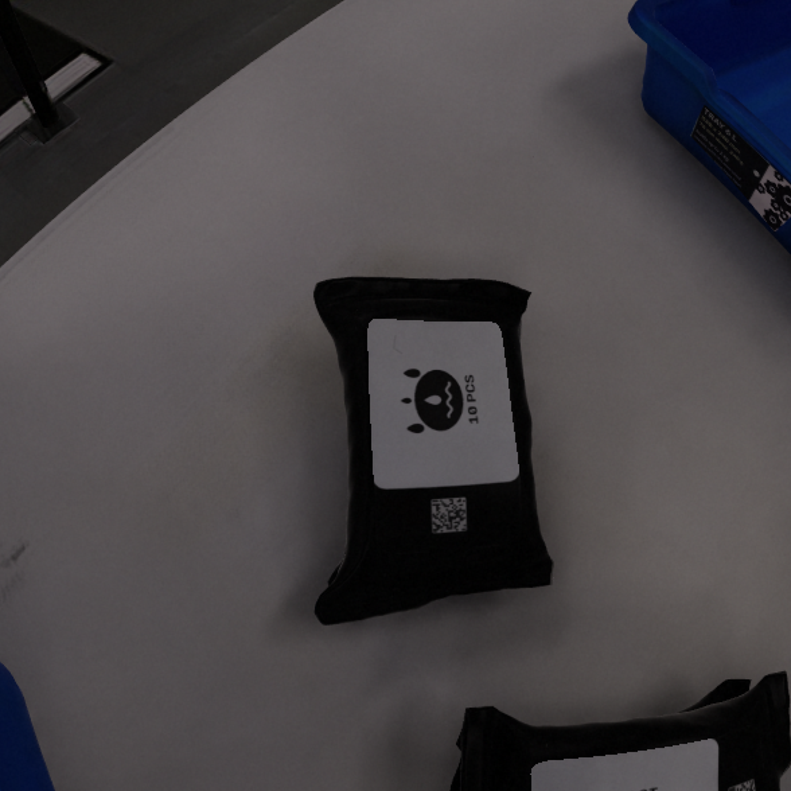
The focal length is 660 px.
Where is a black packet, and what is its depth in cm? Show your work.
Position in the image: (463, 373)
Opposite edges: (433, 278), (434, 601)
Size in pixels = √((434 - 433)² + (601 - 278)²) = 323 px
True size ≈ 13.0 cm
Distance = focal length × true size / size in pixels = 660 × 13.0 / 323 = 26.6 cm
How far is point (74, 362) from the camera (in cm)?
30.4
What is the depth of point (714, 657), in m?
0.244
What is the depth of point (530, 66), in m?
0.437
